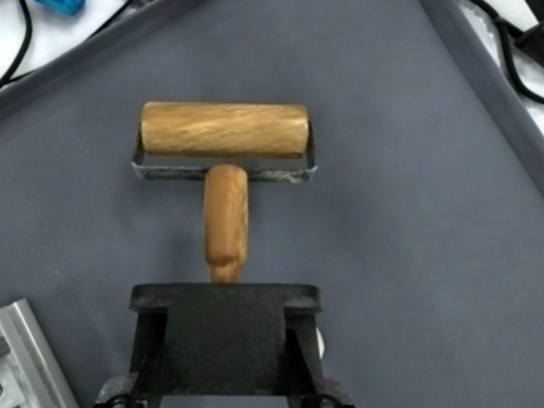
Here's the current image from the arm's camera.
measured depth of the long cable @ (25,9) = 23.3 centimeters
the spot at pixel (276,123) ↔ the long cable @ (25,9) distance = 28.7 centimeters
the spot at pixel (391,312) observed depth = 29.6 centimeters
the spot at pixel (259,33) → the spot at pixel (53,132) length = 23.4 centimeters
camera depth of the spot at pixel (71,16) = 25.4 centimeters
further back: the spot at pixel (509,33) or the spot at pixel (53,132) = the spot at pixel (509,33)
